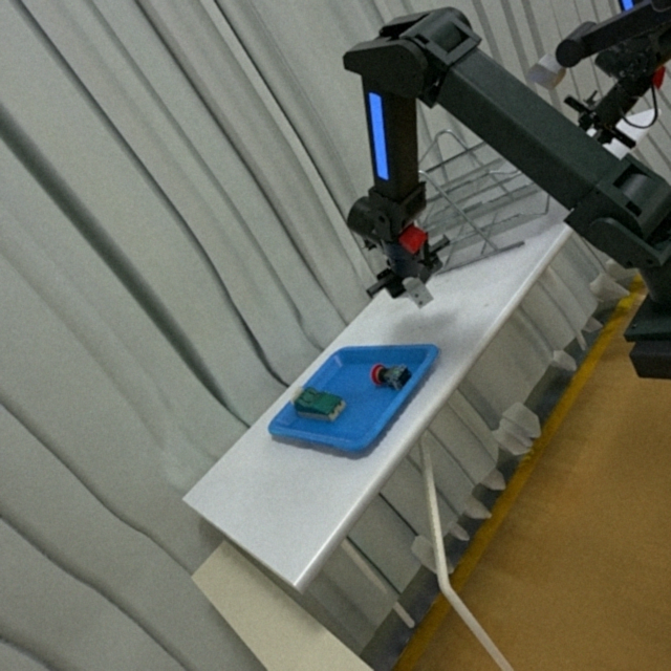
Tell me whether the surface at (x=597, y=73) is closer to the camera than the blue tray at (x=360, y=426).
no

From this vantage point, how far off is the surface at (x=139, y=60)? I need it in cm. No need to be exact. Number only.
102

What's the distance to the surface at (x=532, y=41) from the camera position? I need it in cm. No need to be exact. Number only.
175

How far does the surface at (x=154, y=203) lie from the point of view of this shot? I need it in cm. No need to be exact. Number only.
105

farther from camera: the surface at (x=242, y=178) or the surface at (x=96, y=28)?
surface at (x=242, y=178)

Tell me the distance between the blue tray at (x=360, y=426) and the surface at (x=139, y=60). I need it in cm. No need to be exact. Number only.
80

